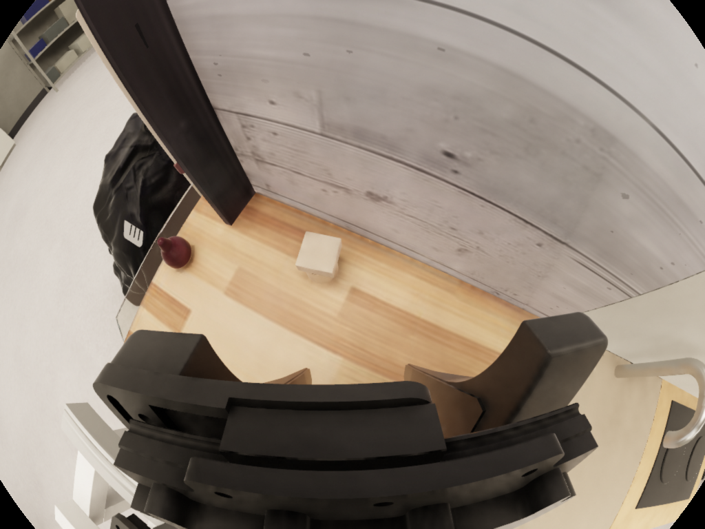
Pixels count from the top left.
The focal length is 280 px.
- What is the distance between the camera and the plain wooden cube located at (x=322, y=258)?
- 20.7 cm.
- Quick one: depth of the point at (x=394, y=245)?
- I'd estimate 24.6 cm.
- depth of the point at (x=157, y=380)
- Maybe 3.5 cm.
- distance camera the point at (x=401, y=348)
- Approximately 22.9 cm.
